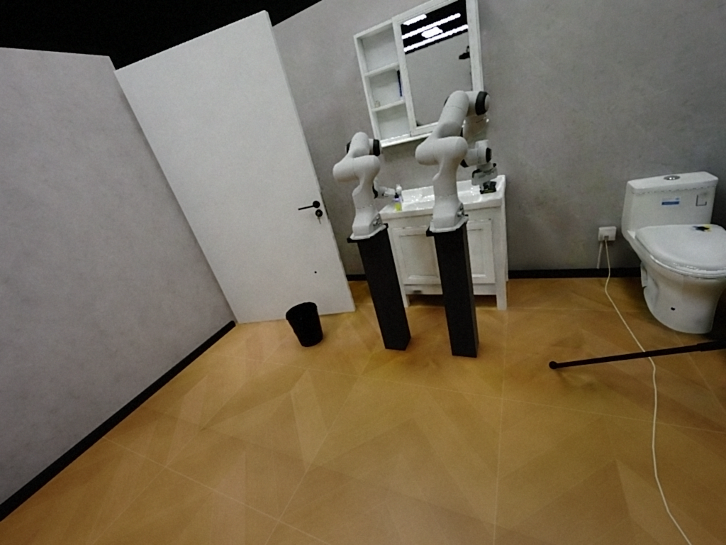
Operator: Is the spot at x=427, y=377 less than 1 metre out from the lens? Write 1 for yes and 0 for no.
Robot: 0
Operator: What's the depth of the spot at x=238, y=38 in this frame? In m, please.
Robot: 1.83 metres
Operator: please estimate depth for the black waste bin at x=300, y=326
In m, please.
Robot: 2.18 metres
Operator: please estimate depth for the spot at x=278, y=147
In m, please.
Robot: 2.08 metres
Operator: In this picture, how far from the camera is the spot at x=412, y=345? In m, please.
Robot: 2.02 metres
